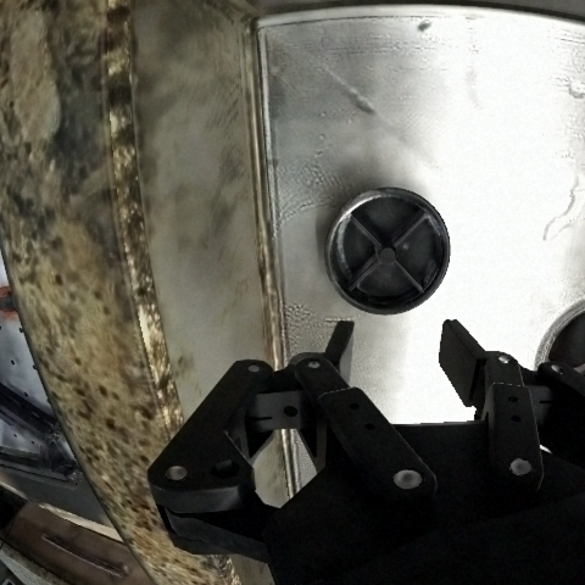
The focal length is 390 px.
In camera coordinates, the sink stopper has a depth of two hundred forty-four millimetres.
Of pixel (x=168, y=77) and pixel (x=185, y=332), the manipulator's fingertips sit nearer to pixel (x=185, y=332).
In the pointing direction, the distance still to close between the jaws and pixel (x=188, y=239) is thirty millimetres.
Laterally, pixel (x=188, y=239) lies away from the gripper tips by one hundred one millimetres to the left.
